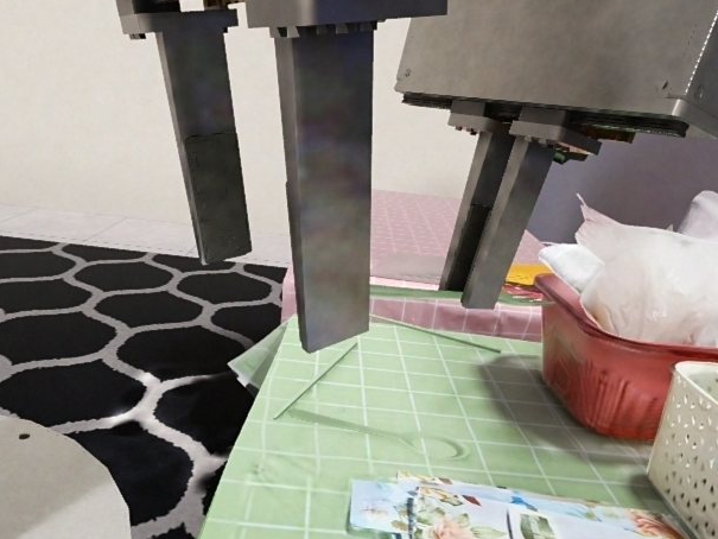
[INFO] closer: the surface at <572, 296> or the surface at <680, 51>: The surface at <680, 51>.
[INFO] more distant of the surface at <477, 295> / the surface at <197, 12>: The surface at <477, 295>.
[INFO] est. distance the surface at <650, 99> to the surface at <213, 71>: 17 centimeters.
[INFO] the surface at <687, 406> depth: 43 centimeters.
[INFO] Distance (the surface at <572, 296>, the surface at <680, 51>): 45 centimeters.
